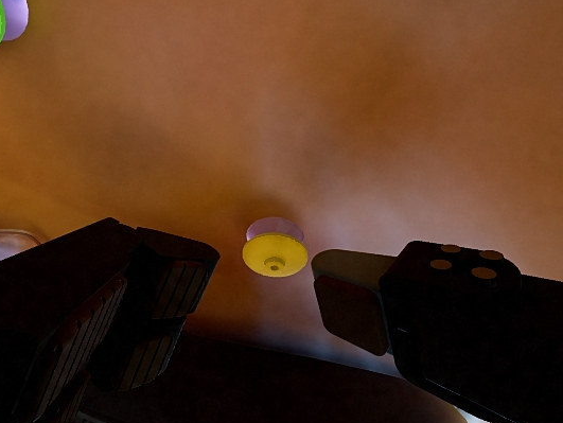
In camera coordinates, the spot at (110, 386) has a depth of 8.1 cm.
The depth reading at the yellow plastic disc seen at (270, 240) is 10.1 cm.
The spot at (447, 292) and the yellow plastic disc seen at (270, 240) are 5.3 cm apart.
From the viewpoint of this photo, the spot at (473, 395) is 7.1 cm away.
